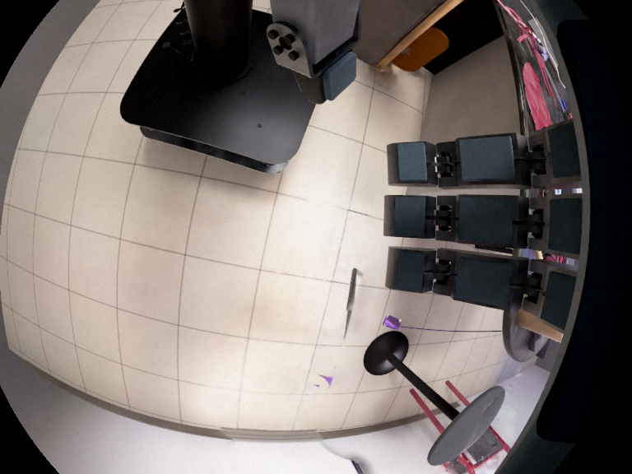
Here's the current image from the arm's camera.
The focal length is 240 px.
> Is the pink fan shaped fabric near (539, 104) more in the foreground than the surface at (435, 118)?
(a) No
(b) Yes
(b) Yes
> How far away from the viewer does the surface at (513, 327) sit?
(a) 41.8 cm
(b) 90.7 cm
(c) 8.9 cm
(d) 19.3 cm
(a) 41.8 cm
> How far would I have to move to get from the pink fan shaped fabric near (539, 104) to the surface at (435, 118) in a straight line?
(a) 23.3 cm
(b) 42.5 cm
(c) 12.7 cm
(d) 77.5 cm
(d) 77.5 cm
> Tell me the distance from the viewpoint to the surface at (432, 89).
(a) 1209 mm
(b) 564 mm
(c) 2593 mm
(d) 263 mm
(a) 1209 mm
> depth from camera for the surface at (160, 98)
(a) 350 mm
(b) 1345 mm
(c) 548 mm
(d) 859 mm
(c) 548 mm
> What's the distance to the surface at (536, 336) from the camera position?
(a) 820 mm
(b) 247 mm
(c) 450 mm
(c) 450 mm
